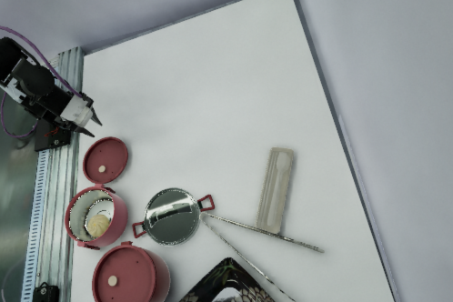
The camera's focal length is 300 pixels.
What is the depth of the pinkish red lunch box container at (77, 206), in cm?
73.5
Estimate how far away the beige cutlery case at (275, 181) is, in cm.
70.2
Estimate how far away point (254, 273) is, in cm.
64.5
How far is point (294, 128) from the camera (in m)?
0.73
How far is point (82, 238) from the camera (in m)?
0.76
